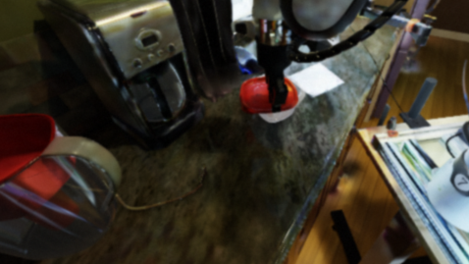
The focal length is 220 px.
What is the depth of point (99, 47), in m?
0.41
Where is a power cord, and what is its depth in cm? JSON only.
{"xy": [117, 196], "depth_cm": 49.5}
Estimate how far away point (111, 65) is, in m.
0.44
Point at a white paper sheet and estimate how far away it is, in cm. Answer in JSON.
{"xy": [321, 81], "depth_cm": 81.3}
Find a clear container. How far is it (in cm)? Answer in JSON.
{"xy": [58, 187], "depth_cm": 32.9}
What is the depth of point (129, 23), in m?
0.43
